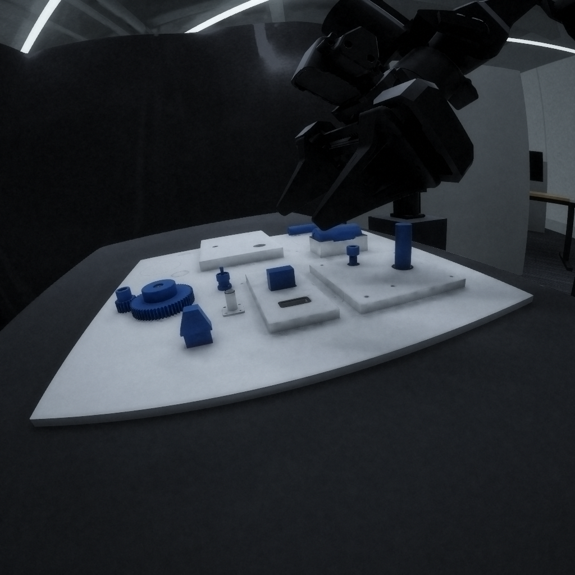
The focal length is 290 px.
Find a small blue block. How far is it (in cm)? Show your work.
Pixel: (196, 334)
Opposite edges: (180, 328), (211, 322)
Span in pixels = sqrt((211 - 180)^2 + (328 - 322)^2) = 32 px
Physical span ≈ 2.1 cm
Depth = focal length * physical span / span in pixels = 290 * 2.1 / 32 = 19.0 cm
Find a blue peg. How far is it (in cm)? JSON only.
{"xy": [401, 243], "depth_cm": 25.2}
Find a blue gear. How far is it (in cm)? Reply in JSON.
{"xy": [121, 300], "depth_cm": 24.7}
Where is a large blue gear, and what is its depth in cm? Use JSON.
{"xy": [164, 306], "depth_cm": 23.0}
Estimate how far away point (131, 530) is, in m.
0.071
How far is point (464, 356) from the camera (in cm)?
15.2
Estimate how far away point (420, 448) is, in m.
0.100
